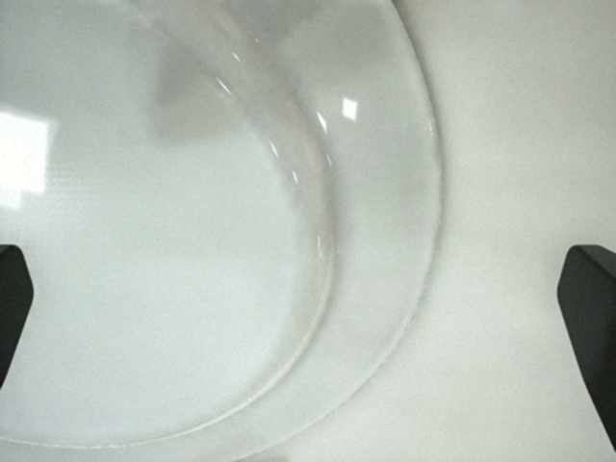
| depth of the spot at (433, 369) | 15.8 centimetres |
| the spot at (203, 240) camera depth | 12.2 centimetres |
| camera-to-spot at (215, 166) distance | 11.2 centimetres |
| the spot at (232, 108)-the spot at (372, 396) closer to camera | the spot at (232, 108) |
